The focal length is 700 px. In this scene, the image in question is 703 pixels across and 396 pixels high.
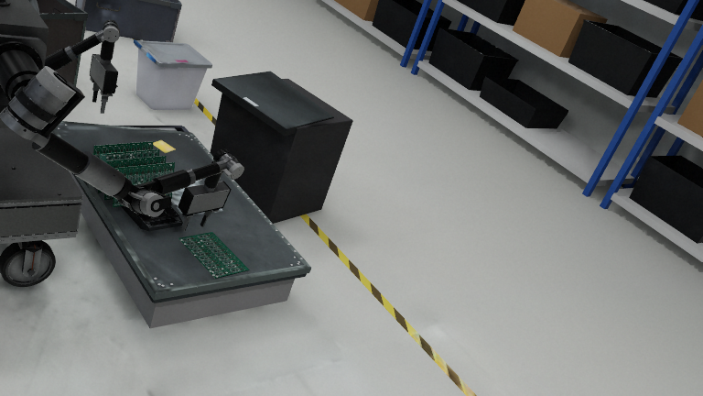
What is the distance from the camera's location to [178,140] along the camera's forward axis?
286.0cm

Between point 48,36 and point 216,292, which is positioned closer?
point 216,292

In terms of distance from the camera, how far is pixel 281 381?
6.887 feet

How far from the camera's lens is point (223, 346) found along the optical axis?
2.151 meters

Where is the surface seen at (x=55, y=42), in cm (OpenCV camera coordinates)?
(-131.9, -69.1, 310.1)

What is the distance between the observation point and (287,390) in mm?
2078

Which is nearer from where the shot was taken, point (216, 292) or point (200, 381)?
point (200, 381)

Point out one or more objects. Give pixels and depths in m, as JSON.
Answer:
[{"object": "green circuit board panel", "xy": [195, 248], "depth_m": 2.248}, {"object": "black box", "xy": [264, 99], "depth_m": 2.755}]

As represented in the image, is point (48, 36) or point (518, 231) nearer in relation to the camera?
point (48, 36)

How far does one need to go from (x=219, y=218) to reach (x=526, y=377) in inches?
48.99

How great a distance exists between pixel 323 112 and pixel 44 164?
3.838 ft

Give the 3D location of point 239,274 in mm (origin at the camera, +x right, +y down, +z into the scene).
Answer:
(-356, 243, 2210)

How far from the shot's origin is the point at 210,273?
216.5cm

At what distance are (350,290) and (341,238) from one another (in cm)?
35.5

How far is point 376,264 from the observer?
2853 mm

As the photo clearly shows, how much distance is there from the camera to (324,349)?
2.290m

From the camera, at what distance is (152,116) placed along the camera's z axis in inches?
131.69

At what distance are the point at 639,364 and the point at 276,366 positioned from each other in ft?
5.184
